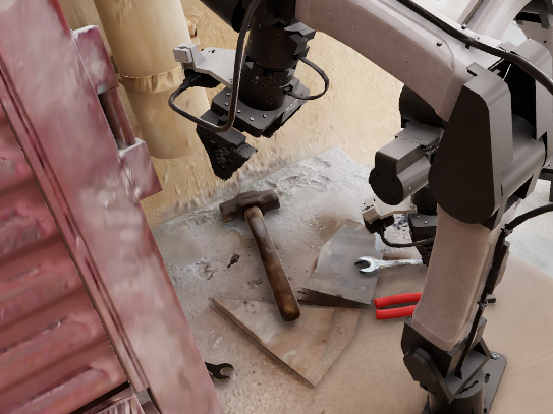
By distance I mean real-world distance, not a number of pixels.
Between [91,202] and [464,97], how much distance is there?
1.284 ft

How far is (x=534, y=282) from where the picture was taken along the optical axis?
0.95 m

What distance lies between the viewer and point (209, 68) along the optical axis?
0.72 meters

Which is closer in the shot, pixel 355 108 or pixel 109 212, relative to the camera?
pixel 109 212

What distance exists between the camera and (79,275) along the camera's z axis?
72.2cm

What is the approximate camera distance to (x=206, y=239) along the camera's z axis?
115.9 cm

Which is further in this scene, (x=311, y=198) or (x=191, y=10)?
(x=311, y=198)

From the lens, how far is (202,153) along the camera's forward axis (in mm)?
1152

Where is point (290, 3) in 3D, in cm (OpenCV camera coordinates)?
(1.3, -17.9, 58.8)

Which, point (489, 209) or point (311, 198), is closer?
point (489, 209)

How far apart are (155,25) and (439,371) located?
534mm

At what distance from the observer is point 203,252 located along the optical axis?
3.716 ft

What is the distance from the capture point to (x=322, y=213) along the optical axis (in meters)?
1.16

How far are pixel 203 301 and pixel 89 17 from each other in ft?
1.48

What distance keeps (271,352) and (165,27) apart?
1.491 feet

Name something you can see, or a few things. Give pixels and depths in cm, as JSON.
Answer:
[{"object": "wooden handled hammer", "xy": [250, 214], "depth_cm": 115.0}, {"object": "brownish triangular sheet scrap", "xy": [318, 340], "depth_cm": 92.4}, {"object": "red handled pliers", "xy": [402, 297], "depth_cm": 95.0}, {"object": "blue-grey wrench", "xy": [382, 264], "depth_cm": 100.3}, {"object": "grey sheet scrap", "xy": [342, 282], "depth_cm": 99.0}]

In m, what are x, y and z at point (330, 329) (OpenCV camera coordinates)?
(0.076, 0.172, 0.936)

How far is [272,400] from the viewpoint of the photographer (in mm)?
863
